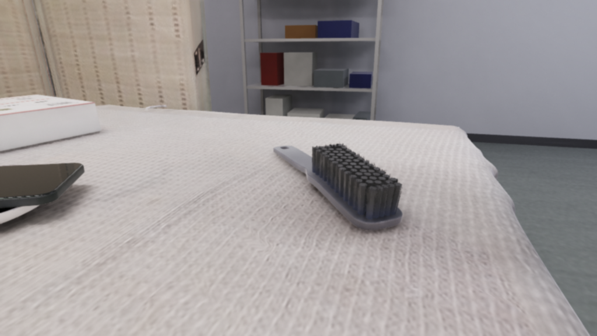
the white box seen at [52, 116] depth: 456 mm
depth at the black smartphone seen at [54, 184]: 259 mm
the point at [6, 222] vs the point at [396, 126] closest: the point at [6, 222]
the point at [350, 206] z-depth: 251 mm
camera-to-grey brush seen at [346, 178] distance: 252 mm
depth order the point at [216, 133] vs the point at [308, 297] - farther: the point at [216, 133]
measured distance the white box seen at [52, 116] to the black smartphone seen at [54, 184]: 256 mm
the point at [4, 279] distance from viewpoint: 187 mm
